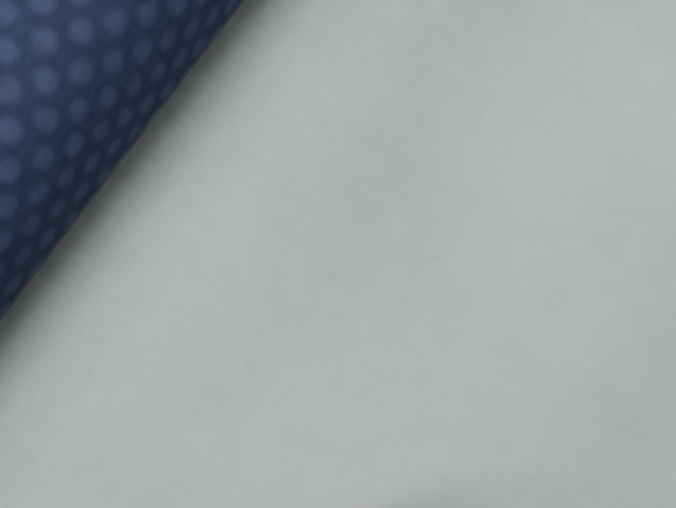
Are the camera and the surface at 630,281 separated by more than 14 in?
No.
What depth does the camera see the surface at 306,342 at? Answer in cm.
18.3 cm.
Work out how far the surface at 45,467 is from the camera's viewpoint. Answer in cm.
18.1 cm.
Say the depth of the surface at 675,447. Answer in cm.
17.5 cm.
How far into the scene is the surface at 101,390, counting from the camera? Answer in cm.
18.3 cm.
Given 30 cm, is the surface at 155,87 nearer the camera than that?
Yes.
